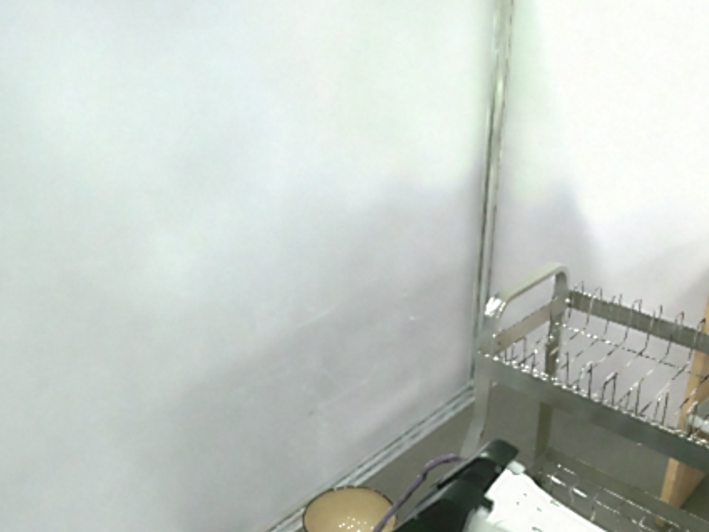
What depth does the camera see the spot at <500, 268> at? A rough figure will do. Tell me briefly. -> Around 55 inches.
Which has the lower depth value, the spot at <325, 511> or the spot at <577, 250>? Tell me briefly. -> Going with the spot at <325, 511>.
Depth to the spot at <694, 176>, please. A rough figure will do. Tell me briefly. -> 42 inches or so.
For this photo, is the spot at <440, 189> or the spot at <45, 270> closer to the camera? Tell me briefly. -> The spot at <45, 270>.
What depth does the camera see the spot at <71, 489> at? A rough figure will do. Tell me briefly. -> Looks like 33 inches.
I'd like to know the distance between the spot at <694, 176> and the spot at <325, 511>. A rough figure will do. Tell me briefly. -> Just about 31 inches.
